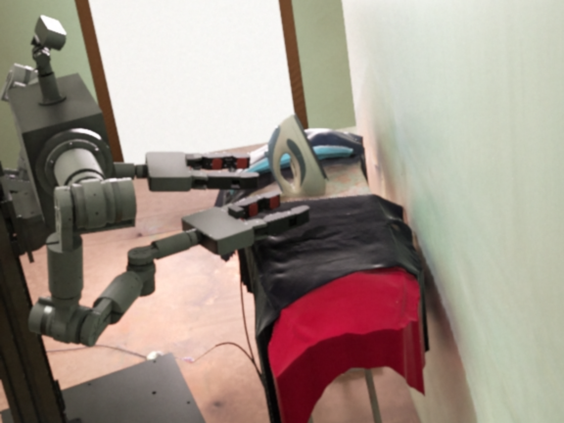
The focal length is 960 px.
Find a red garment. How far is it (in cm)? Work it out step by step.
Pixel: (390, 331)
Edges: (270, 361), (423, 338)
Size in pixels = √((423 − 270)² + (361 − 338)²) = 155 px
Physical size ≈ 35.6 cm
Distance from the camera = focal length × physical size ÷ size in pixels = 960 × 35.6 ÷ 155 = 220.5 cm
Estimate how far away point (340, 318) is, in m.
2.141
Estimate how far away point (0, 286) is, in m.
2.325
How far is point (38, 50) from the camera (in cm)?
219.6
